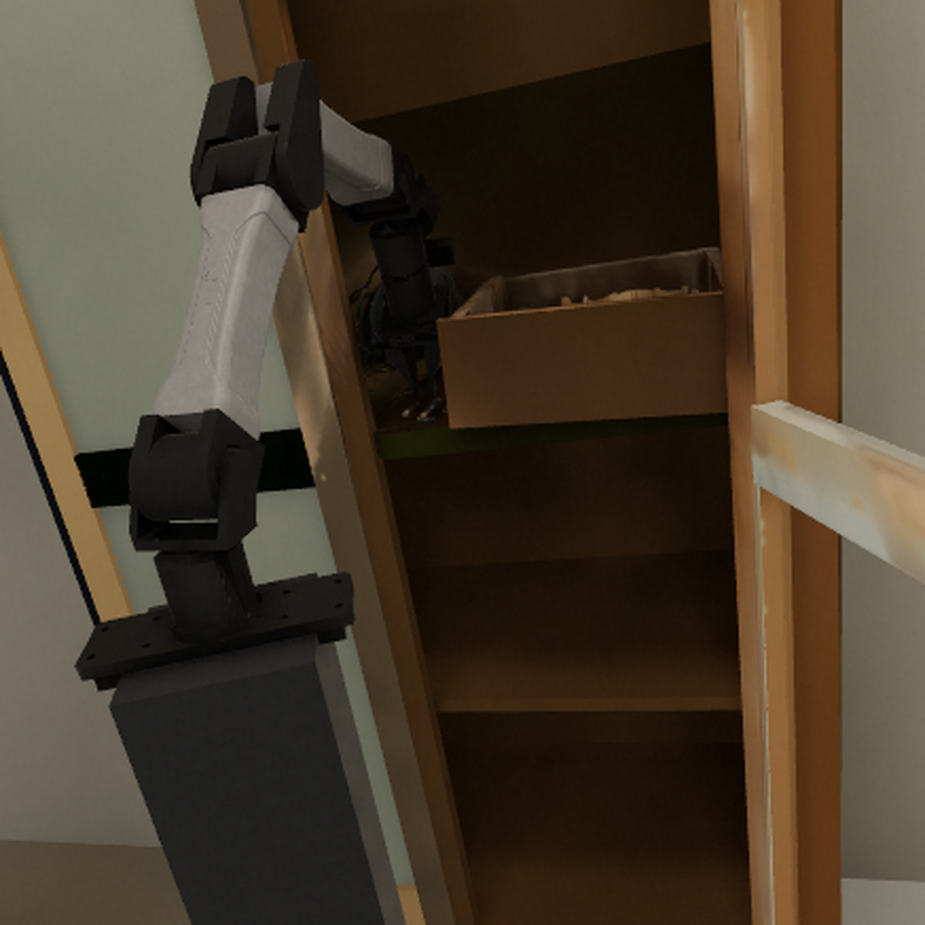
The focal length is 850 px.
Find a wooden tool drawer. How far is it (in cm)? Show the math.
Position in the image: (547, 343)
Opposite edges: (440, 347), (723, 329)
Size in pixels = sqrt((723 - 440)^2 + (347 - 329)^2) = 284 px
True size: about 28.6 cm
Depth = focal length * true size / size in pixels = 850 * 28.6 / 284 = 85.6 cm
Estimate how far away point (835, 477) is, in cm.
69.4
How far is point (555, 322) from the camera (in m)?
0.880
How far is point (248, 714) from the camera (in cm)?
57.6
